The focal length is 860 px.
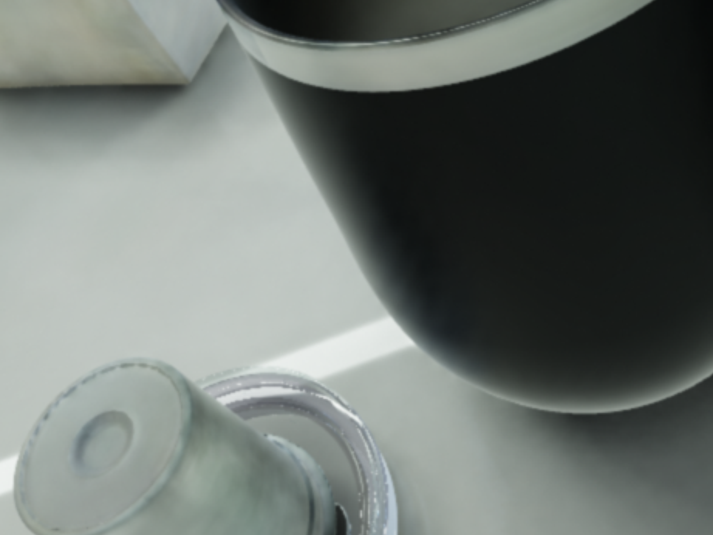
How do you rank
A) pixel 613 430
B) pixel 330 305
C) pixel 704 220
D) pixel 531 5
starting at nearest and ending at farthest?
pixel 531 5 < pixel 704 220 < pixel 613 430 < pixel 330 305

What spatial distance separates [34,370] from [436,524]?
0.466 ft

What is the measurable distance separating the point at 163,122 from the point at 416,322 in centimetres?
19.3

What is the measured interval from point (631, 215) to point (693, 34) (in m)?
0.03

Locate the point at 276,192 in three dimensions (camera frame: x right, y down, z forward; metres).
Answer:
(-0.025, -0.023, 0.269)

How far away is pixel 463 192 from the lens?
11.3 cm

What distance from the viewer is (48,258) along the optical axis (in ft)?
0.97

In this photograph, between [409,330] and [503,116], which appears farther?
[409,330]

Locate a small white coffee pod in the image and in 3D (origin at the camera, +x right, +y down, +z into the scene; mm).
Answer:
[177,487], at (-31, 38, 149)

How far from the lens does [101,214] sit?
0.979 ft

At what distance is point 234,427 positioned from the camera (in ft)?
0.55

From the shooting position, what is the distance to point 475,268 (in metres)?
0.13

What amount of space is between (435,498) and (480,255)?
85 mm

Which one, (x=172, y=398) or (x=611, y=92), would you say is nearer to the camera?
(x=611, y=92)

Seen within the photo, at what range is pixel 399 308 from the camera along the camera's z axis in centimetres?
15.2

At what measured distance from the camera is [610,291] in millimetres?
125

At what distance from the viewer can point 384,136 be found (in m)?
0.11

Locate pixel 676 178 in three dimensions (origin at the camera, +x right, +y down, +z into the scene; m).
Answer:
(0.042, -0.012, 0.112)
